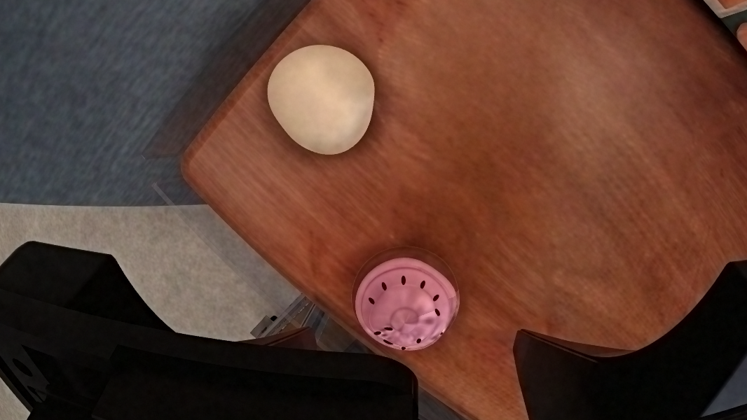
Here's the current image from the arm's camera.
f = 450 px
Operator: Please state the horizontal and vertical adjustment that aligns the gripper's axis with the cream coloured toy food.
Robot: 3.7 cm left; 7.1 cm up
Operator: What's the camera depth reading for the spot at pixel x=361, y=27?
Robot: 22.5 cm
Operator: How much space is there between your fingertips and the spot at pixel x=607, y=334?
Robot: 14.6 cm
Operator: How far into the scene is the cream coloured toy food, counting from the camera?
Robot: 19.0 cm
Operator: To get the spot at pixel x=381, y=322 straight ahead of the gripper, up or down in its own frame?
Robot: down
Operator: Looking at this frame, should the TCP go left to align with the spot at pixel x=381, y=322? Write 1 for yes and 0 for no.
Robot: 1
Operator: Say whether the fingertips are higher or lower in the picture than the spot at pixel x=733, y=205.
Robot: lower
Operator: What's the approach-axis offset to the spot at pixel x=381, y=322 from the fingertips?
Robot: 2.5 cm
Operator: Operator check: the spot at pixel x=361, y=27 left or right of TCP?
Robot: left
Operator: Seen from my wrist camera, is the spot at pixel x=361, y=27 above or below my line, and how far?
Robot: 8.5 cm up
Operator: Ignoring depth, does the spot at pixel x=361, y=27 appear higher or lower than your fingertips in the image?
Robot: higher
